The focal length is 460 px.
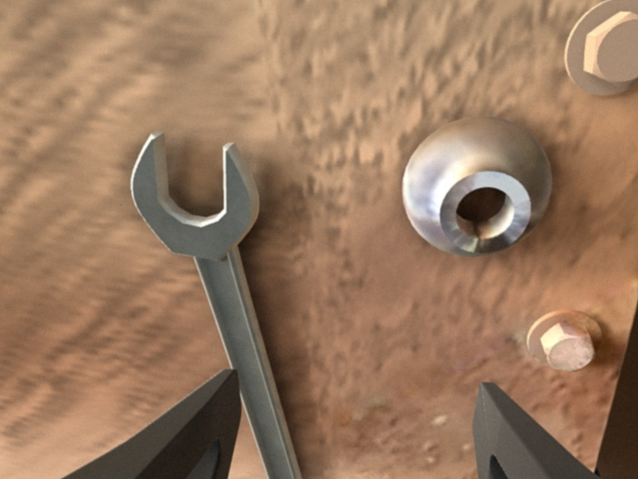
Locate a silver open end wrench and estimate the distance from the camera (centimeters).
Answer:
(236, 330), 16.8 centimeters

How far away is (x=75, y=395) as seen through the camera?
0.693 feet

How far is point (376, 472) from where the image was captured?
0.665 ft

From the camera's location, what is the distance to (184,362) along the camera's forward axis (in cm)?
19.1

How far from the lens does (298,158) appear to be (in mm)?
143

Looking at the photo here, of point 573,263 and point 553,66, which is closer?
point 553,66

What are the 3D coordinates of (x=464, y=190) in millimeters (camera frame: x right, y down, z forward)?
(37, -12, 115)

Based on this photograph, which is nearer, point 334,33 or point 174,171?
point 334,33

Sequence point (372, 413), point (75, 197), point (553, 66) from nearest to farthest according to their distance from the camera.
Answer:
point (553, 66) < point (75, 197) < point (372, 413)

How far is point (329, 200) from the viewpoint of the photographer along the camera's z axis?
0.484 ft

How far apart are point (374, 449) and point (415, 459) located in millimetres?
18

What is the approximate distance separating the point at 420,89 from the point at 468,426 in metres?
0.134

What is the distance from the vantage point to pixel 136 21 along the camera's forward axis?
13.2 centimetres

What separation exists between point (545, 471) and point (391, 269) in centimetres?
9.4

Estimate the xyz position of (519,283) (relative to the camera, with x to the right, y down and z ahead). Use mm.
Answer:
(68, 15, 150)

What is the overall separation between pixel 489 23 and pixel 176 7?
0.276 feet

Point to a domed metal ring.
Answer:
(467,157)

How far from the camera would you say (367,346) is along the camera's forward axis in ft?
0.564

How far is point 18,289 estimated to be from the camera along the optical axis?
0.617 feet
